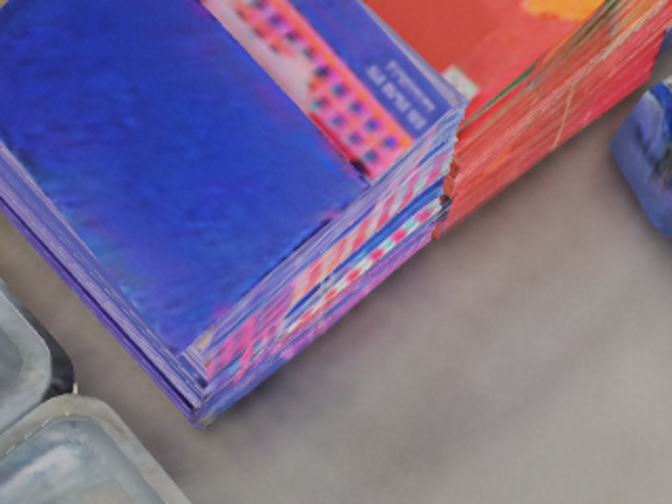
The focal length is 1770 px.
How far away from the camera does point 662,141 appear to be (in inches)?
37.56

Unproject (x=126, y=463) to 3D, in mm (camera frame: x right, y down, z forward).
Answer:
(-103, 105, 880)

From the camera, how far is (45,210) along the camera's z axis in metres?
0.881

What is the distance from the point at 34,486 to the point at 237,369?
0.380 ft

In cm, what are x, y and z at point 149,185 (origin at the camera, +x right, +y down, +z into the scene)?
(-8.2, -3.0, 78.6)

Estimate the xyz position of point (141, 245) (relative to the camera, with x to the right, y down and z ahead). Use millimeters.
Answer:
(-86, -3, 786)

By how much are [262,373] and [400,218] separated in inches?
4.92

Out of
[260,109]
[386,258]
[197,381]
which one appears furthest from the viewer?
[386,258]

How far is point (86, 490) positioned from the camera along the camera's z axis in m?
0.877

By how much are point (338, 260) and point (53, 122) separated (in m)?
0.155

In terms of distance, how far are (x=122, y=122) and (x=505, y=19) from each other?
0.207 m

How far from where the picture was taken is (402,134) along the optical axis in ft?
2.557

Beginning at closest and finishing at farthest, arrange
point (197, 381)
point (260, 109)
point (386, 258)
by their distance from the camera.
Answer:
1. point (260, 109)
2. point (197, 381)
3. point (386, 258)

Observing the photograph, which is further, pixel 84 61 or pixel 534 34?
pixel 534 34

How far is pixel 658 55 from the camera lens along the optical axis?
1036 mm

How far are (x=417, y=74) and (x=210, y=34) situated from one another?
9.4 cm

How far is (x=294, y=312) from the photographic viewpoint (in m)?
0.870

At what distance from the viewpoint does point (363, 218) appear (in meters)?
0.830

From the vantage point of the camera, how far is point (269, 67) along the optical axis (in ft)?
2.581

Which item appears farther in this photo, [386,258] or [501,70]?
[386,258]

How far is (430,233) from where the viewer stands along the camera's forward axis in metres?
0.976

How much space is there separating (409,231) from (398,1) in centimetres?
12.5
